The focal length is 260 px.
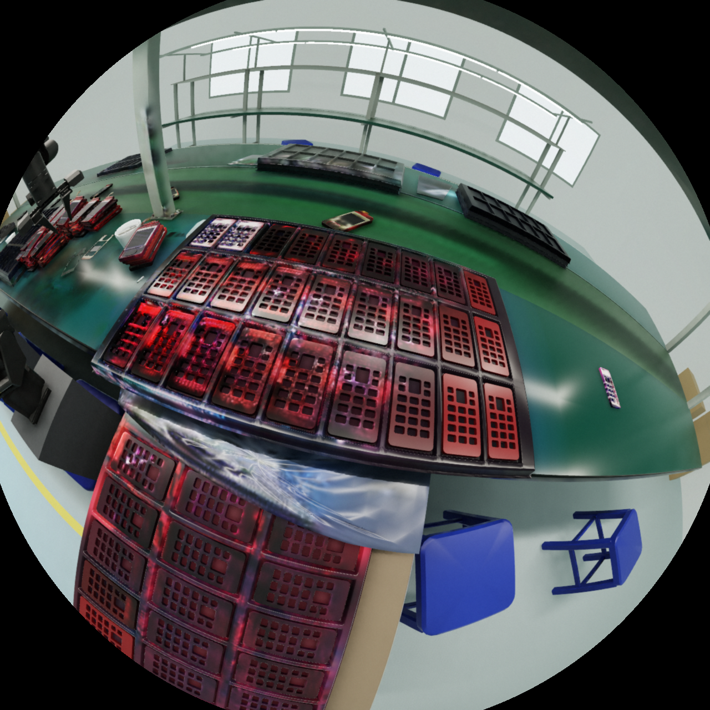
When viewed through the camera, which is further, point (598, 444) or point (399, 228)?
point (399, 228)

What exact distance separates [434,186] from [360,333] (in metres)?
0.804

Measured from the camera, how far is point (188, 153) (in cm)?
77.9

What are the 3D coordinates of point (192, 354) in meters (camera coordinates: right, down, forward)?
(-0.193, -0.001, 0.267)

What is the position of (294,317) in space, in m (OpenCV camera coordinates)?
(-0.076, -0.048, 0.318)

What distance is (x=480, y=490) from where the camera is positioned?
0.953 meters

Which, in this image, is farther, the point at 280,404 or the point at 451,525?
the point at 451,525

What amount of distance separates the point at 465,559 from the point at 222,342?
67.8cm

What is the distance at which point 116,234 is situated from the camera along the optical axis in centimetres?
33.0

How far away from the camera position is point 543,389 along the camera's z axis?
35.2 cm

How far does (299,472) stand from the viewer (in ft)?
0.908

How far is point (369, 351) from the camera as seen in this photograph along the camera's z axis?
311 mm

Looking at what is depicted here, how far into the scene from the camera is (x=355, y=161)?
67.7cm

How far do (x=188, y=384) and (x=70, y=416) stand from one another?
0.838ft

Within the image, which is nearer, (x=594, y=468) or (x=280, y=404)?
(x=280, y=404)

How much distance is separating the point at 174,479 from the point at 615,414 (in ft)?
2.659

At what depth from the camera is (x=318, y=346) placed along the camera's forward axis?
303mm
